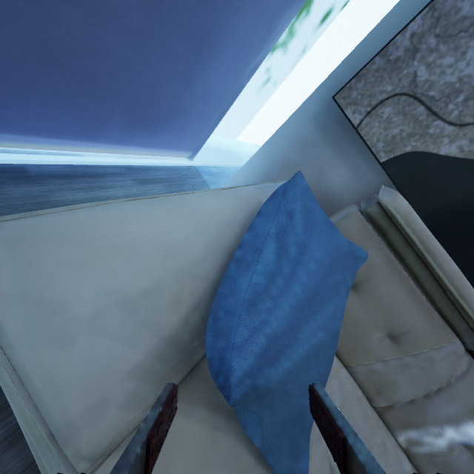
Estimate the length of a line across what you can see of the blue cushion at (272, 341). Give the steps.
Real size ≈ 39.5 cm
Endpoints: (247, 435), (313, 194)
Size in the image = √((313 - 247)² + (435 - 194)²) = 250 px
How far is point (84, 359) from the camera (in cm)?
18.9
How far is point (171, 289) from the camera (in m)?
0.25
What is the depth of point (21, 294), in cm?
17.5
